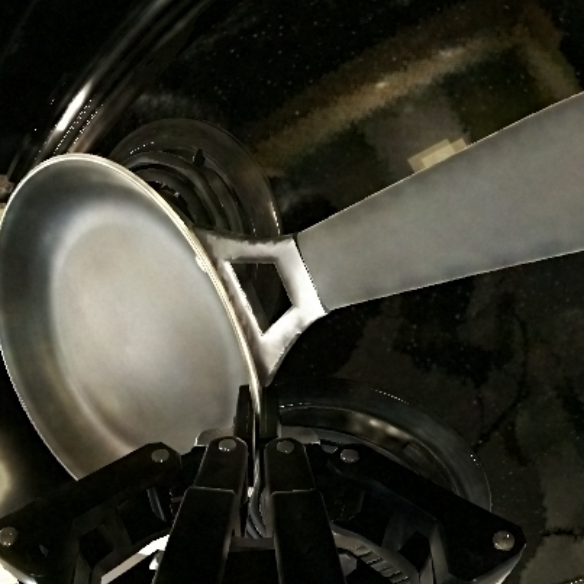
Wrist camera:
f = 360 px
I'd like the distance from the camera to the grey frying pan at <139, 348>. Use inches. Format: JSON
Answer:
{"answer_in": 7.3}
I'd like the distance from the camera to the surface at <497, 349>. Use inches. Format: JSON
Answer:
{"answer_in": 6.8}
I'd like the distance from the camera to the surface at <376, 190>. Use inches. Format: JSON
Answer:
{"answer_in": 7.2}
I'd like the distance from the camera to the surface at <31, 403>. Use inches. Format: JSON
Answer:
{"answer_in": 8.0}
